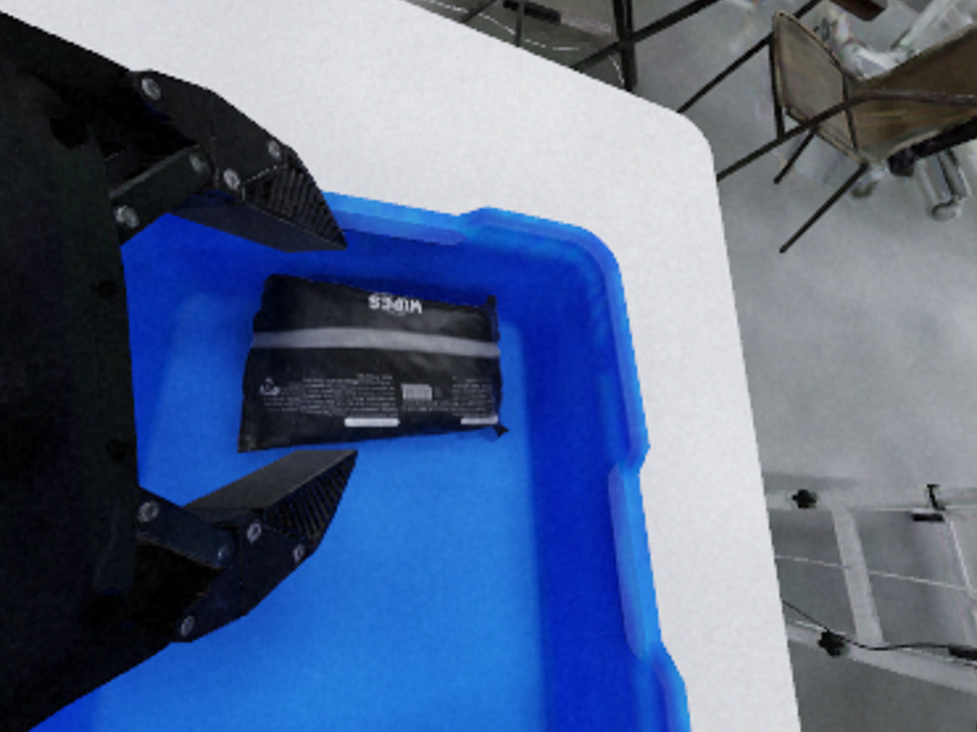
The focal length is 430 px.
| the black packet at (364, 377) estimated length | 124 millimetres. |
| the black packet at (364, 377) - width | 72 millimetres. |
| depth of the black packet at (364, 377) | 201 millimetres. |
